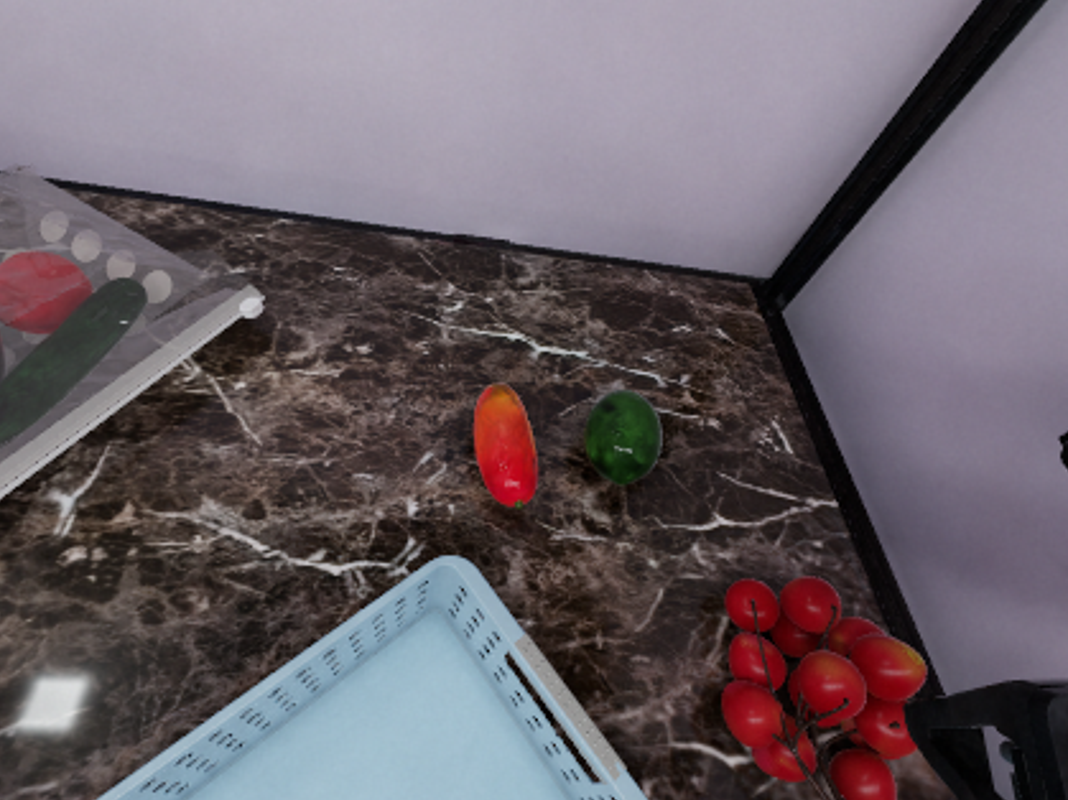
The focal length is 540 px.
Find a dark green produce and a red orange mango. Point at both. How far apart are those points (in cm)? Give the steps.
Dark green produce: at (628, 424), depth: about 43.0 cm
Red orange mango: at (498, 406), depth: about 44.0 cm
Difference in the image plane: about 10.6 cm
Depth difference = 44.0 - 43.0 = 1.0 cm
Straight-line distance = sqrt(difference in the image plane^2 + depth difference^2) = sqrt(10.6^2 + 1.0^2) = 10.6 cm
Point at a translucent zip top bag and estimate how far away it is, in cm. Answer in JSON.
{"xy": [8, 240], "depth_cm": 41.2}
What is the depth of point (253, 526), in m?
0.392
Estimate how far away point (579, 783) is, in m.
0.304
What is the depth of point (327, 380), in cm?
47.7
